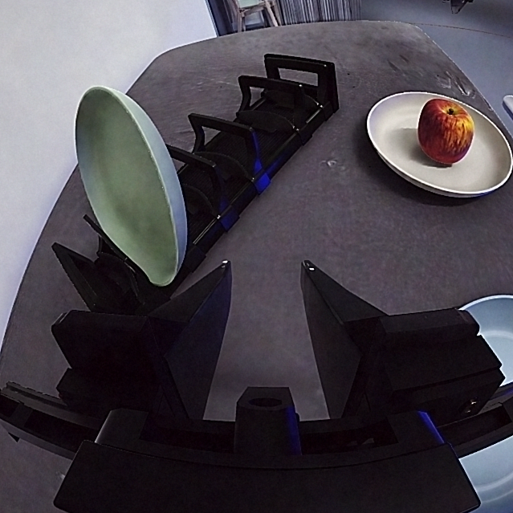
From the current fingertip position, the red apple is reached by moving 7.4 inches to the right, 2.8 inches up and 6.6 inches forward.
To line the gripper up with the green plate @ (122,145), it should move 5.3 inches to the left and 1.9 inches up.
To line the gripper up with pixel (262,367), it should move 0.1 inches to the left and 4.9 inches down.
Relative to the jaws and in their own frame, pixel (59,289) is 11.1 inches to the left, 5.0 inches down and 5.6 inches forward.
The fingertips would come level with the green plate @ (122,145) after a forward move of 5.4 inches.
The forward offset of the black plate rack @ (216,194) from the gripper's fingertips along the tool axis is 6.5 inches.
Compared with the jaws, the black plate rack is off to the left.
Relative to the jaws, the side-to-side position of pixel (415,247) is 5.8 inches to the right.
